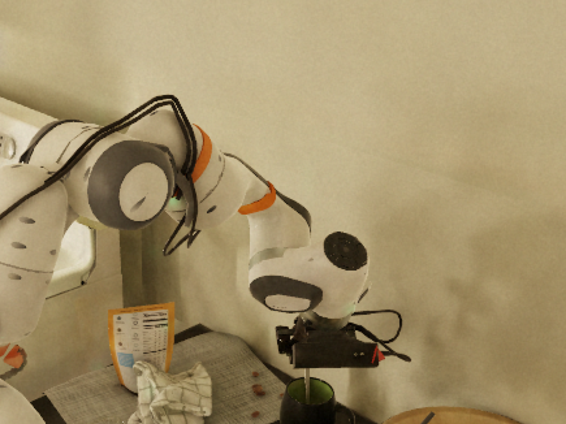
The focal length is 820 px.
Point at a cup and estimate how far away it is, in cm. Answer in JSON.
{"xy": [298, 416], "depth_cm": 145.6}
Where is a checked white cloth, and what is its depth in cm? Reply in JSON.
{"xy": [168, 396], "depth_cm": 153.9}
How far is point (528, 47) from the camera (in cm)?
114.2
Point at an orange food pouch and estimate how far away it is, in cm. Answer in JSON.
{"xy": [130, 340], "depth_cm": 160.8}
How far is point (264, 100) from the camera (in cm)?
155.7
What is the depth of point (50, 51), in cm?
208.0
